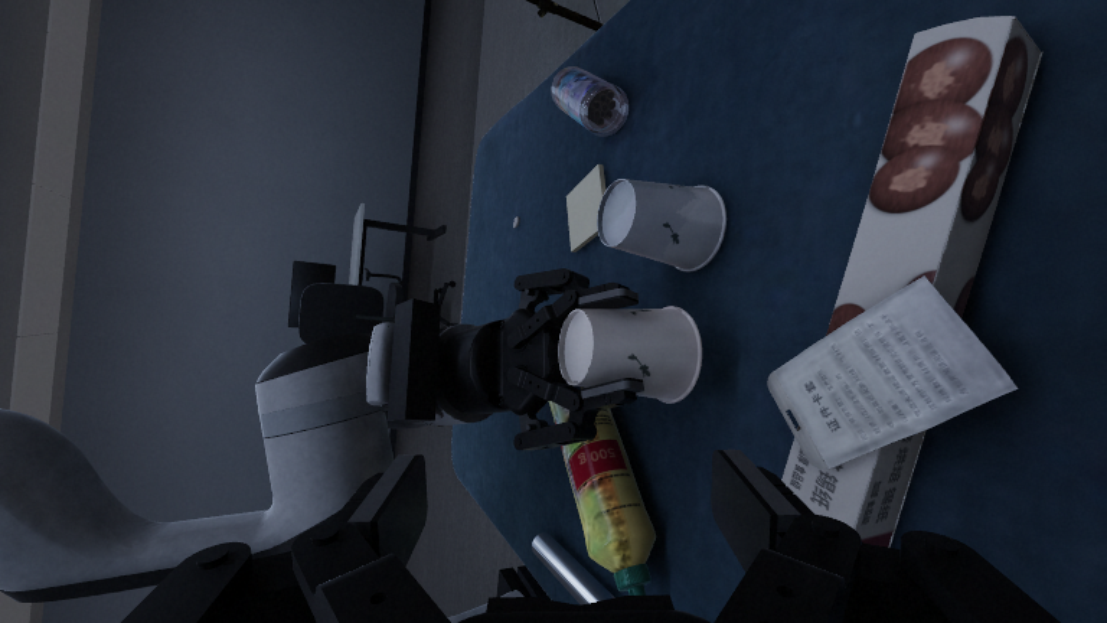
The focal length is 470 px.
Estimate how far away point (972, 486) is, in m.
0.226
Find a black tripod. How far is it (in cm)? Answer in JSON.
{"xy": [541, 5], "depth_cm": 115.9}
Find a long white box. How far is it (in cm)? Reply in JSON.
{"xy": [960, 160], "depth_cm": 20.4}
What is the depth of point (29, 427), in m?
0.336
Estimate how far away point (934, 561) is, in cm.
8.5
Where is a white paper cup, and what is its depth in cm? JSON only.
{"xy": [643, 351], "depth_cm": 31.5}
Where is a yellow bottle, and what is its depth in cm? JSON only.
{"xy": [604, 514], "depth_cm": 40.1}
